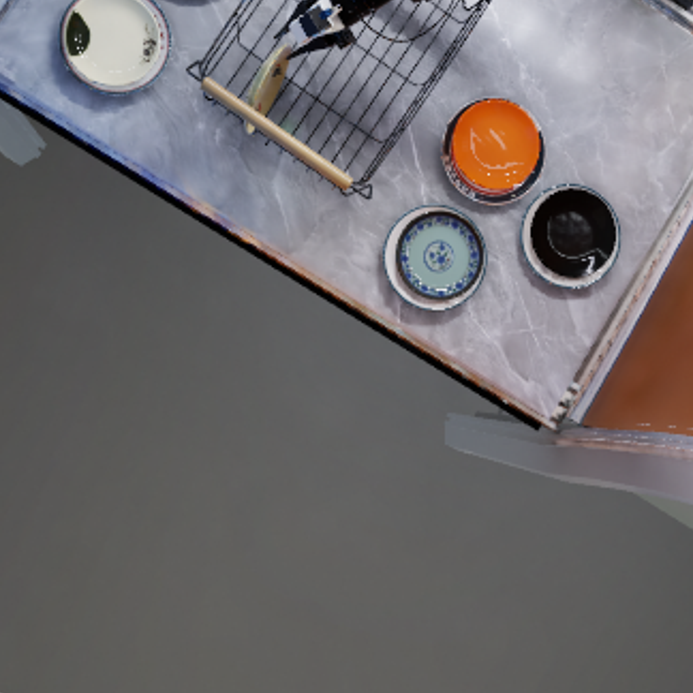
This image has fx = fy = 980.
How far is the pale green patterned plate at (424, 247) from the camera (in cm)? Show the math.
True size: about 15.4 cm
Edges: (439, 209), (439, 301)
Size in pixels = 301 - 209 = 92 px
Depth = focal length * true size / size in pixels = 980 * 15.4 / 92 = 164.0 cm
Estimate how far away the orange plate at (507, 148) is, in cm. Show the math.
True size: about 15.1 cm
Edges: (495, 101), (495, 190)
Size in pixels = 190 - 101 = 89 px
Depth = focal length * true size / size in pixels = 980 * 15.1 / 89 = 166.3 cm
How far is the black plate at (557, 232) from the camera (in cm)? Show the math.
True size: about 15.2 cm
Edges: (573, 188), (573, 277)
Size in pixels = 277 - 188 = 89 px
Depth = focal length * true size / size in pixels = 980 * 15.2 / 89 = 167.4 cm
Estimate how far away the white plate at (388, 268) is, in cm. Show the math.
True size: about 18.1 cm
Edges: (435, 203), (435, 311)
Size in pixels = 311 - 203 = 108 px
Depth = focal length * true size / size in pixels = 980 * 18.1 / 108 = 164.2 cm
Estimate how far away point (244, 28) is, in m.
1.623
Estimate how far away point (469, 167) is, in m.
1.655
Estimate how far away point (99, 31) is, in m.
1.582
